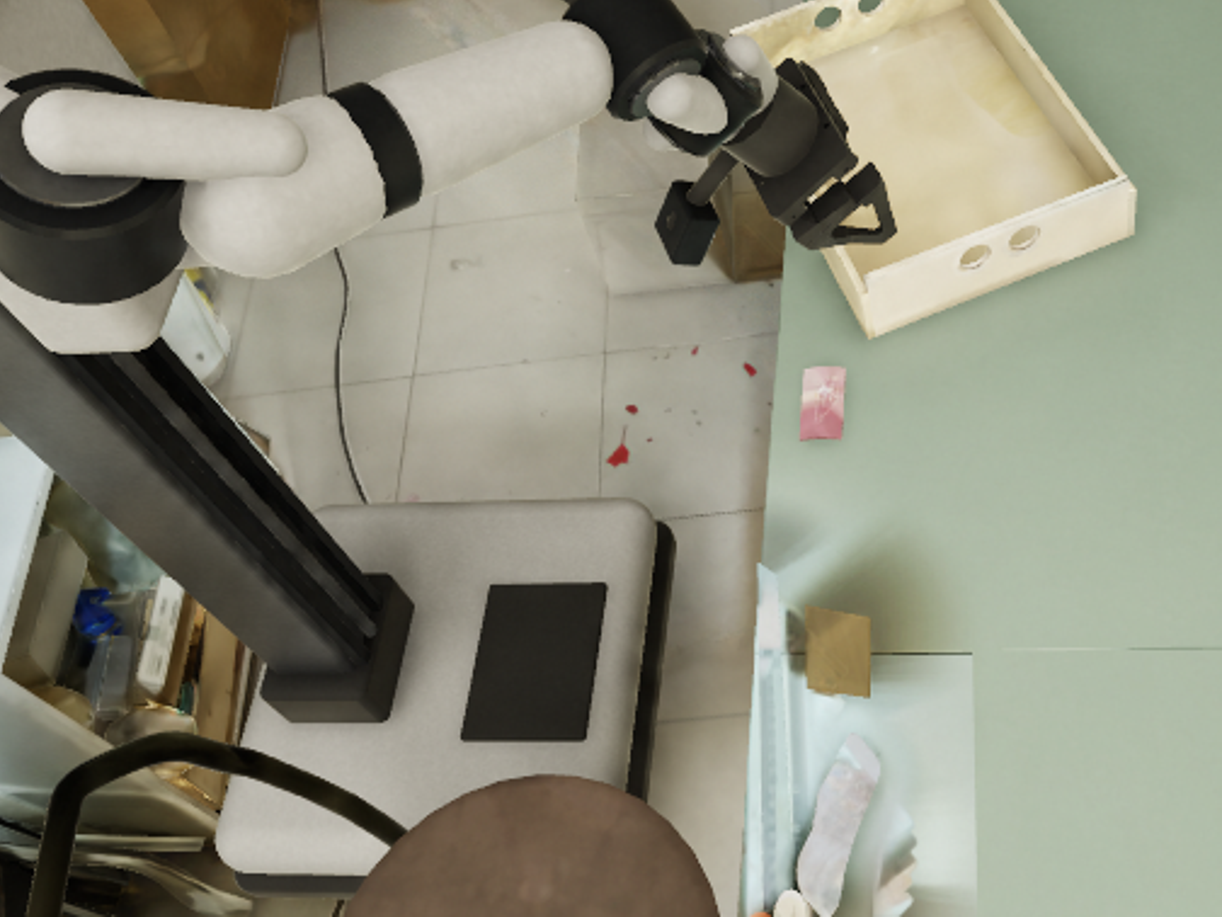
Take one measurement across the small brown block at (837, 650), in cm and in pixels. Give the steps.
True size ≈ 5.8 cm
Opposite edges: (837, 611), (837, 693)
Apparent size = 693 - 611 = 82 px
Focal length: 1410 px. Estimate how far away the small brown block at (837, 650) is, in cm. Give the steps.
Depth = focal length × true size / apparent size = 1410 × 5.8 / 82 = 99.7 cm
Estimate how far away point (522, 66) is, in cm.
70.1
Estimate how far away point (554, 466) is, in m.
2.060
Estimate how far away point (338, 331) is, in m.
2.250
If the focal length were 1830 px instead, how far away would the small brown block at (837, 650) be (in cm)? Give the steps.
Depth = focal length × true size / apparent size = 1830 × 5.8 / 82 = 129.4 cm
